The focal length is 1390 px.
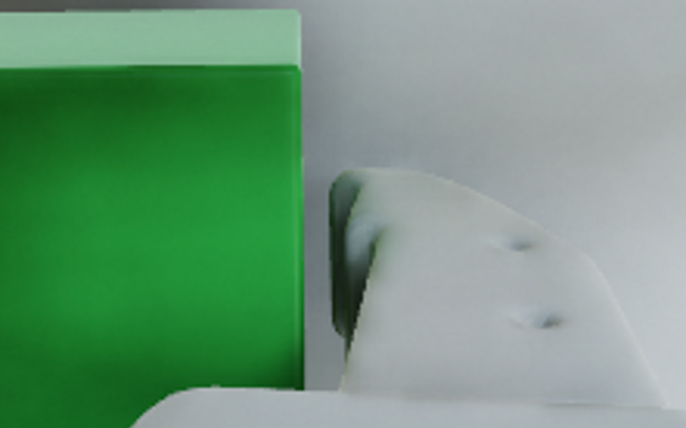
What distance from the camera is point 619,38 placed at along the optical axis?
0.105 meters

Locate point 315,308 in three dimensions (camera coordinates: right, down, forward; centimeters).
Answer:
(-0.2, 0.7, 11.0)

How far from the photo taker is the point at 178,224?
0.232ft

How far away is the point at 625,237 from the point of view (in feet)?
0.358

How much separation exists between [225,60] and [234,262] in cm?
1.0

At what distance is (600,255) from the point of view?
0.109 m

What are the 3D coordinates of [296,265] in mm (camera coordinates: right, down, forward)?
(-2, 3, 71)

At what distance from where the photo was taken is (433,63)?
10.5cm

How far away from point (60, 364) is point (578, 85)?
0.050 m

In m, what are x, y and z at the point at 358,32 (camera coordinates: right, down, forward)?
(0.001, -0.014, 0.104)

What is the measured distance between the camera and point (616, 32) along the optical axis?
105 mm

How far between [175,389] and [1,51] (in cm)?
2.0

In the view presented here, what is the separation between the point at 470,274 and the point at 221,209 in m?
0.013

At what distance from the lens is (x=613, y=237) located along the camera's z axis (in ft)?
0.357

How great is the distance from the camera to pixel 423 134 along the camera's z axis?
0.349ft

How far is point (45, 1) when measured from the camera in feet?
0.337
